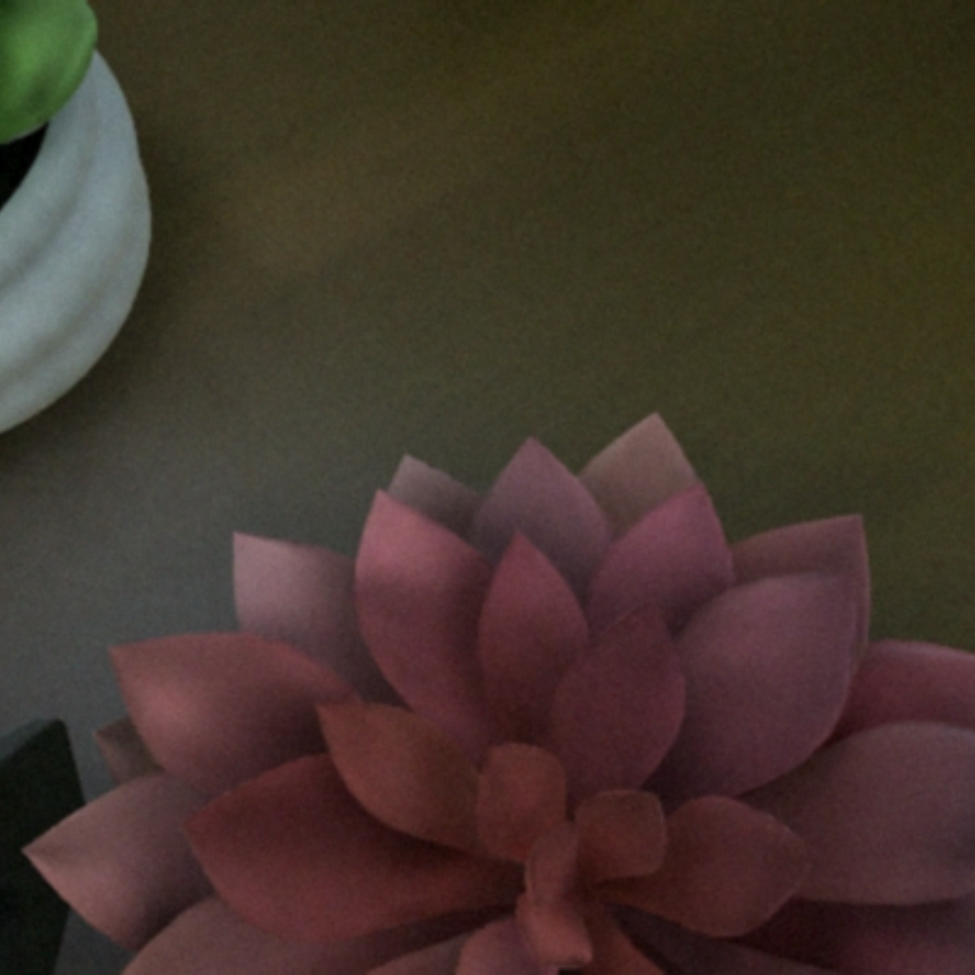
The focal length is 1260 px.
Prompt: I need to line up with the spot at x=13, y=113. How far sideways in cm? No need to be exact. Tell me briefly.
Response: Around 5 centimetres left.

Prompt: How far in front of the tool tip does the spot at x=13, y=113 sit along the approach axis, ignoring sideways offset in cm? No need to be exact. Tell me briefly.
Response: Approximately 4 centimetres.

